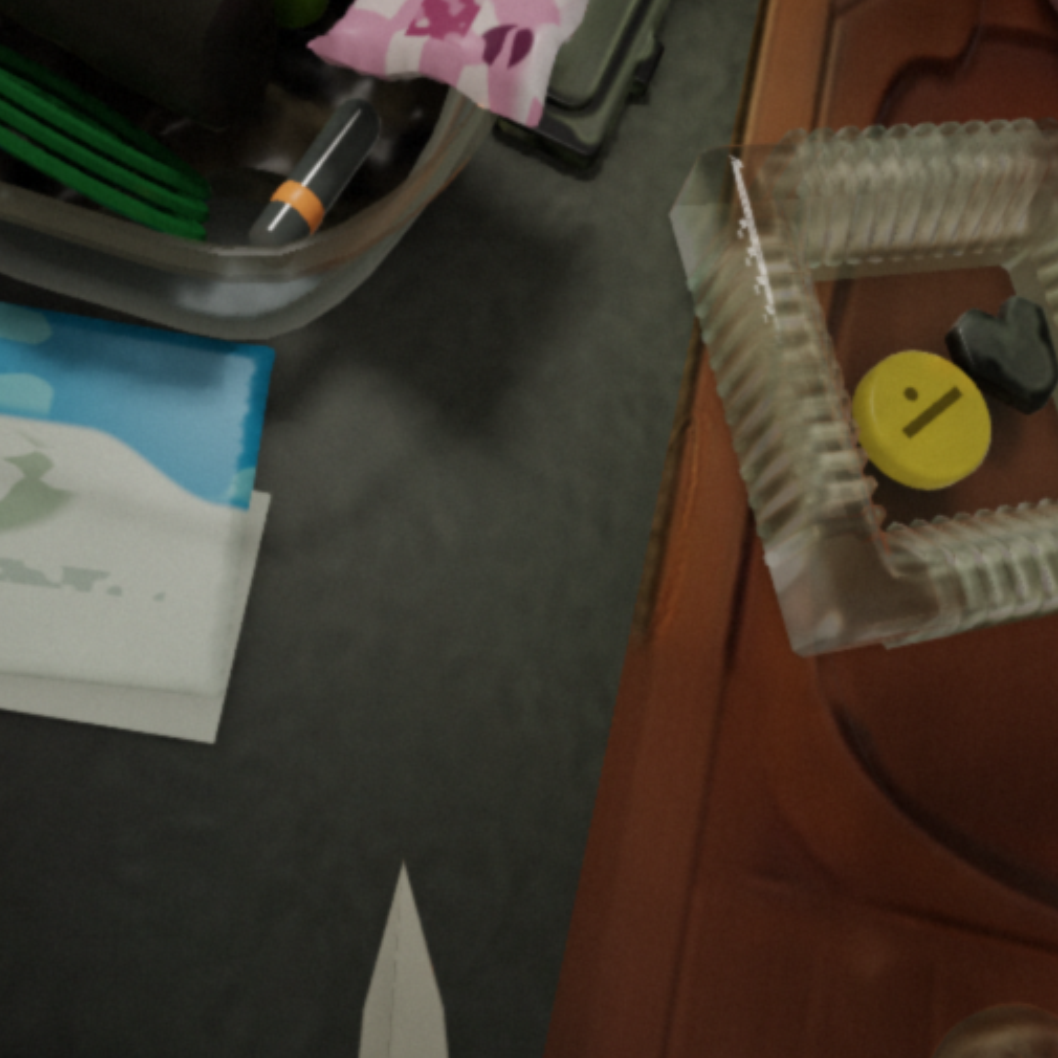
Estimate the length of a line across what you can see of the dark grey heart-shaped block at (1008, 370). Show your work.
Actual size ≈ 3.5 cm
Edges: (991, 314), (1021, 412)
Apparent size = √((1021 − 991)² + (412 − 314)²) = 102 px
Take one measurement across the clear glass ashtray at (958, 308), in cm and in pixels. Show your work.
Actual size ≈ 16.8 cm
Edges: (913, 127), (1036, 619)
Apparent size = √((1036 − 913)² + (619 − 127)²) = 507 px
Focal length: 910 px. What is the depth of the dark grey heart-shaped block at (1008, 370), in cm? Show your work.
Depth = focal length × actual size / apparent size = 910 × 3.5 / 102 = 31.2 cm
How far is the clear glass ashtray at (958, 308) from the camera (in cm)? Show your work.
Depth = focal length × actual size / apparent size = 910 × 16.8 / 507 = 30.2 cm
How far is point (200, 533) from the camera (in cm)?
26.4
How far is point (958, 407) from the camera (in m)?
0.301
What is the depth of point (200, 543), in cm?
26.3
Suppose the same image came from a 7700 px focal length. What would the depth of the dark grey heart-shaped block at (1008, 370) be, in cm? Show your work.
Depth = focal length × actual size / apparent size = 7700 × 3.5 / 102 = 264.2 cm
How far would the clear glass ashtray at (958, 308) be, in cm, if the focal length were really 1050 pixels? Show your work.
Depth = focal length × actual size / apparent size = 1050 × 16.8 / 507 = 34.8 cm
